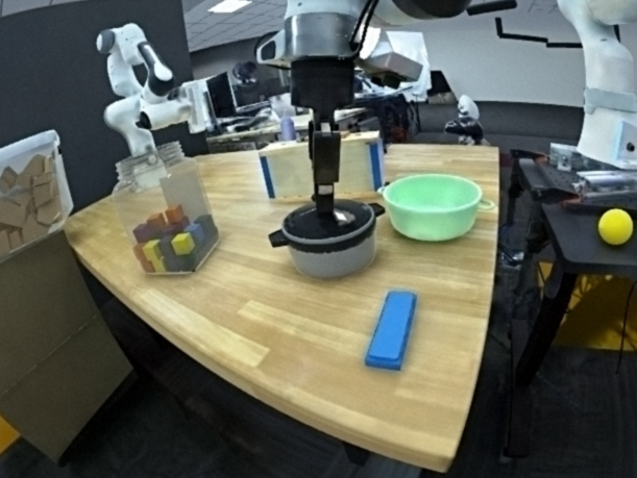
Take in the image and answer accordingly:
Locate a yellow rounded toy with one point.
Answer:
(612, 230)

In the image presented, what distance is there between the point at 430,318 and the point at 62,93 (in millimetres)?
2182

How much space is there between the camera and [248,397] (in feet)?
3.437

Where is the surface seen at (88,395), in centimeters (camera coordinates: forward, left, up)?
(72.8, 79.9, -55.0)

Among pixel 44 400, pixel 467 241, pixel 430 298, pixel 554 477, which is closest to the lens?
pixel 430 298

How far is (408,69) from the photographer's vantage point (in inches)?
10.29

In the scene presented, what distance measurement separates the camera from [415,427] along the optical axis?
0.188 meters

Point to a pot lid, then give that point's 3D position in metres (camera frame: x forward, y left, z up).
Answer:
[353, 215], at (0.371, -0.044, 0.030)

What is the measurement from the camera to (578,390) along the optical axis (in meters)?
0.700

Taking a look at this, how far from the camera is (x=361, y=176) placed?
575 mm

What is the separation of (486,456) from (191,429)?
1.030 meters

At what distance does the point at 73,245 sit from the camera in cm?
68.5

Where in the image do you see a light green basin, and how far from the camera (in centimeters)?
[432, 216], 37.6 centimeters

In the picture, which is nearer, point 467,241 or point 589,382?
point 467,241

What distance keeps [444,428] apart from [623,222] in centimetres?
36.9

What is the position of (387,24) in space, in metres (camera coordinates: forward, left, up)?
(0.292, -0.081, 0.261)

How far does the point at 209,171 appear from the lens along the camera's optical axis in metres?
1.120

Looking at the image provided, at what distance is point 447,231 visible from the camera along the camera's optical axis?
388mm

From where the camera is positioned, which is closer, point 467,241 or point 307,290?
point 307,290

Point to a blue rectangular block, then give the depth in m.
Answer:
(384, 342), 0.255 m

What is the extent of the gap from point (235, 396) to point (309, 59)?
1176 mm
